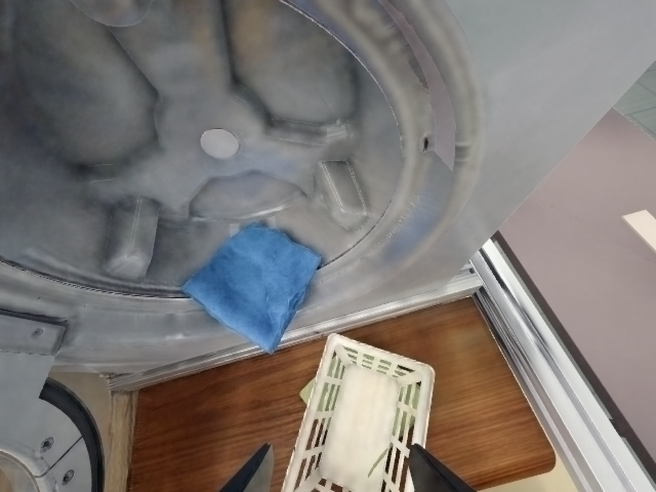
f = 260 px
Input: Depth-wise, which is further back, point (125, 1) or the cream plastic basket at (366, 426)? Answer in a sentence.
Output: I think the cream plastic basket at (366, 426).
Input: Which is farther out, the blue cloth at (261, 269) or point (401, 131)? Answer in a sentence.
Output: The blue cloth at (261, 269) lies farther out.
Input: Can you see whether point (575, 237) or point (129, 134) is farther from the camera? Tell me briefly.
Output: Probably point (575, 237).
Input: How far back from the lens is point (501, 371) (cm)? Tell me briefly.
Output: 29 centimetres, roughly.
Input: Is it the case that point (522, 141) lies farther from the camera than point (368, 211)? (Y/N)
Output: N.
Input: how far is point (129, 134) from the blue cloth at (261, 269) in real life
Give it in cm. Answer in a sentence.
Output: It's about 15 centimetres.
